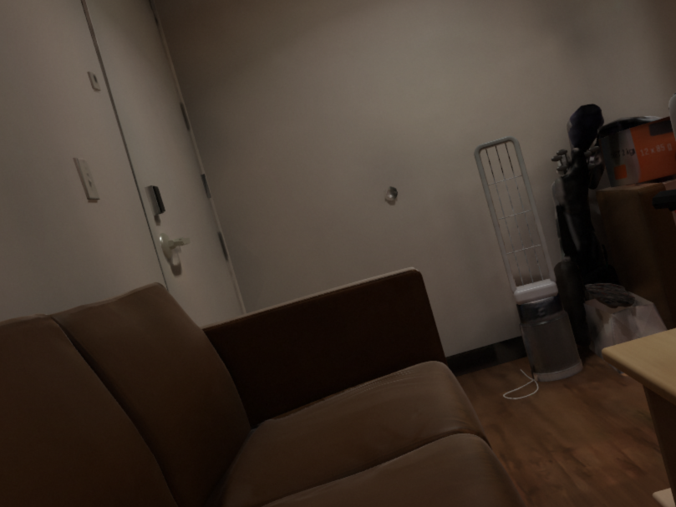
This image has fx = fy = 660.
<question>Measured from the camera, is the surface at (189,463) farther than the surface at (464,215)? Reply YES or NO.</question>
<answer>NO</answer>
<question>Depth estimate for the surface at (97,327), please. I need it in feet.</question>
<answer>About 4.1 feet</answer>
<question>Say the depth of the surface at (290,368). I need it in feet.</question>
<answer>About 5.7 feet</answer>
